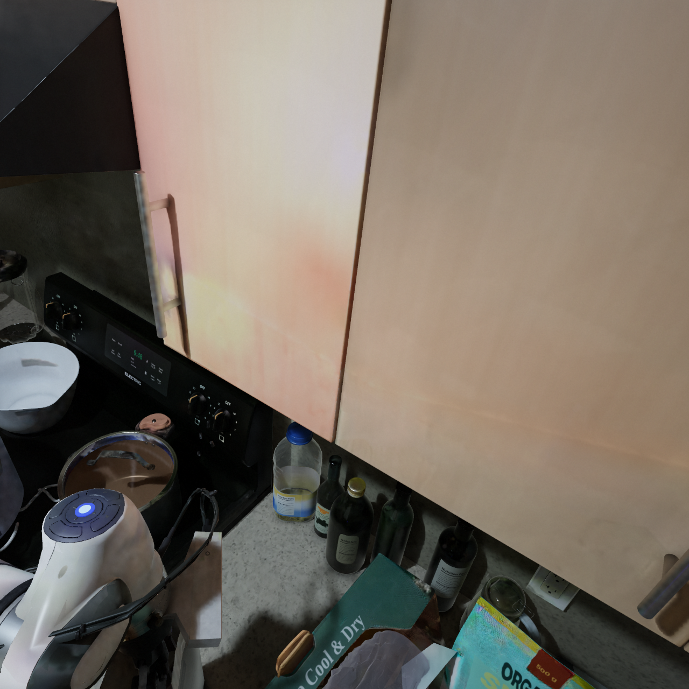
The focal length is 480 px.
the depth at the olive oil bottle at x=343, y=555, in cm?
98.6 centimeters

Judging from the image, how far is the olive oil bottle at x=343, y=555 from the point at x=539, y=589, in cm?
37.5 centimeters

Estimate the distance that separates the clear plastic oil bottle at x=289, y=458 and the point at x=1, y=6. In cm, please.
81.9 centimeters

